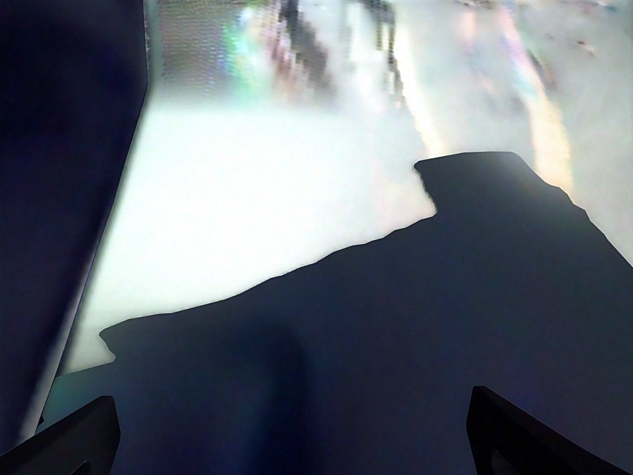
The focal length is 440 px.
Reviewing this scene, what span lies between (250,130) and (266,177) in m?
0.038

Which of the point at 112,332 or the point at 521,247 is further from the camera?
the point at 521,247

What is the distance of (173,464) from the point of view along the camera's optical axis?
0.162 m

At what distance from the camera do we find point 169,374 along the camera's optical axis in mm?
181

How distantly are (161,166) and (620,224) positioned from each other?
25.2 cm

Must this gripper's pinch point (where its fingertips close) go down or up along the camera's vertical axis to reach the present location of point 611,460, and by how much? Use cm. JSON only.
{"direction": "down", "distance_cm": 4.0}

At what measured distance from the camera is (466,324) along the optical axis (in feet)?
0.637

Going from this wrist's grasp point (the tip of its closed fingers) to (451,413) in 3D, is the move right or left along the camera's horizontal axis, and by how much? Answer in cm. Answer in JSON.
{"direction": "right", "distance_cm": 5.9}

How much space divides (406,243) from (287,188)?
71 millimetres

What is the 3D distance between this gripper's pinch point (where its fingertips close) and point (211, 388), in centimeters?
7.7

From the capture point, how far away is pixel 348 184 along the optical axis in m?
0.243

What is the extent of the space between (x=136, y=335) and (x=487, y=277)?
0.534ft

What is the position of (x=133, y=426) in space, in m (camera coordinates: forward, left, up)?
(0.170, 0.071, -0.073)

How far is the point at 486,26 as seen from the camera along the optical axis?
32.6 cm

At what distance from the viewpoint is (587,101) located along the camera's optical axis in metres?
0.285

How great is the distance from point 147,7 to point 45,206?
0.189 metres

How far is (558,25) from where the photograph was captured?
12.95 inches

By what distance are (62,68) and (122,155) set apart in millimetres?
86

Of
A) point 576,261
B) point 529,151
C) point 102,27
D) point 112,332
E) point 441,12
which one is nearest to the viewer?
point 112,332

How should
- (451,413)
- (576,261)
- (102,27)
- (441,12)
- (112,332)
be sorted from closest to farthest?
(451,413) < (112,332) < (576,261) < (102,27) < (441,12)

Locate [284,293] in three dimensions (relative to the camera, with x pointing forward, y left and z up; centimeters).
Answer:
(20.4, 1.5, -2.6)

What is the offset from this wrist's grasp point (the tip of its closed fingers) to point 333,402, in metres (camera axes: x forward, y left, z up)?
(0.064, -0.012, -0.022)

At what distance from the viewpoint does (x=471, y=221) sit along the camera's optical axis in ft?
0.751

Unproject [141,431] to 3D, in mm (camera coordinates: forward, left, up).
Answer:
(169, 68, -75)

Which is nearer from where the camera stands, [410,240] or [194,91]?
[410,240]

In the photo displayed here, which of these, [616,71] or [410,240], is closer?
[410,240]

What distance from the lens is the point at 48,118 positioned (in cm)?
25.3
